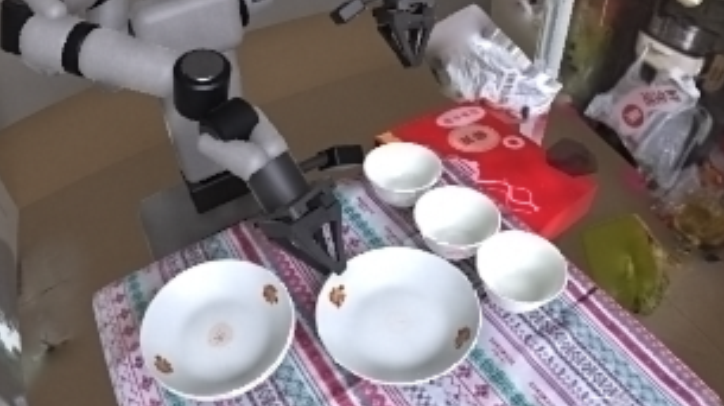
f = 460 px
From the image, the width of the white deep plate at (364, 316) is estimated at 17.8 cm.
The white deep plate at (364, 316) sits 51.2 cm from the camera.
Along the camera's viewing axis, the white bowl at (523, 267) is 55.5 cm out.
